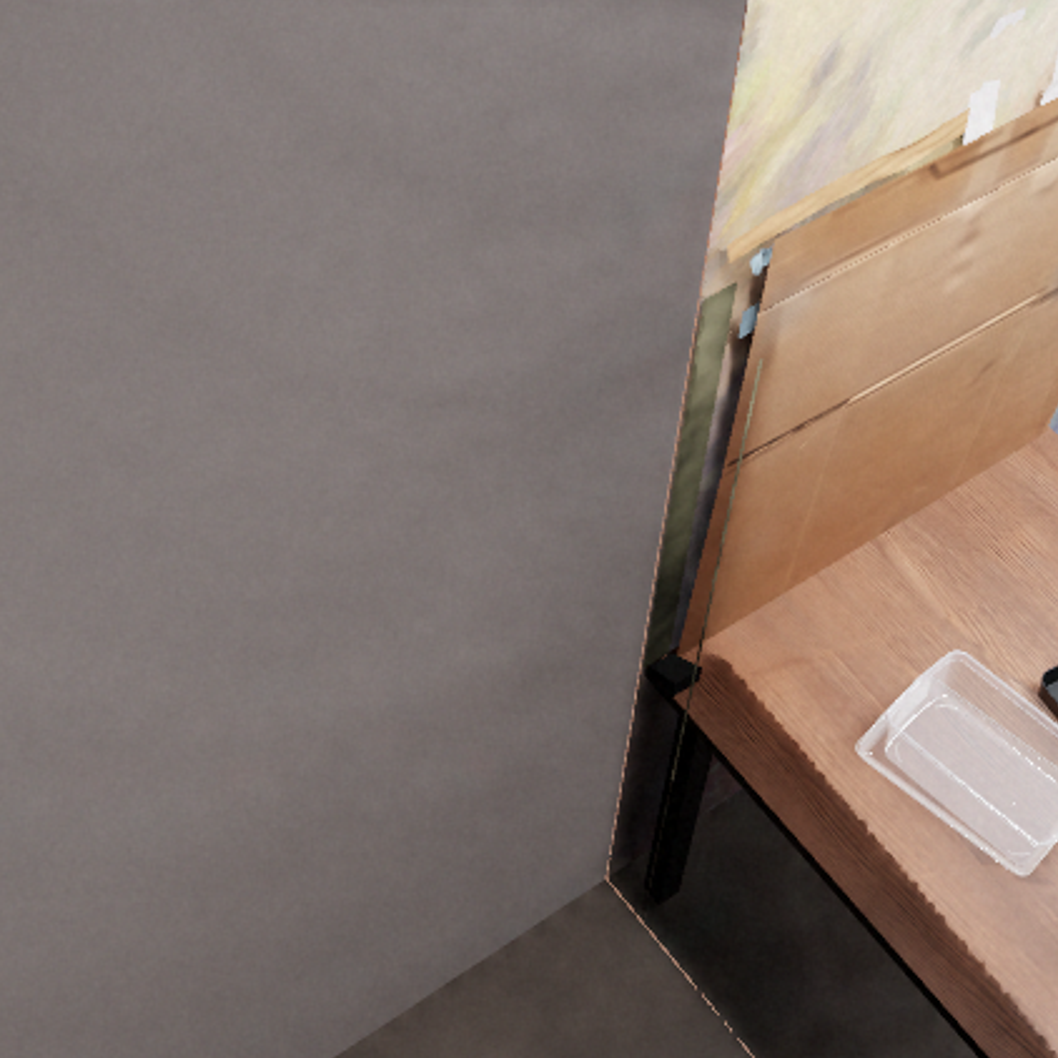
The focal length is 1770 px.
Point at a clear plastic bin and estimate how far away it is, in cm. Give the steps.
Position in the image: (1014, 775)
Opposite edges: (947, 809), (1032, 705)
Apparent size = √((1032 - 947)² + (809 - 705)²) = 134 px
Real size ≈ 20.4 cm
Distance = focal length × real size / apparent size = 1770 × 20.4 / 134 = 269.5 cm
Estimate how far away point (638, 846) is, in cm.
338.0
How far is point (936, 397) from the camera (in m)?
2.649
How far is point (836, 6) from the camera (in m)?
1.801
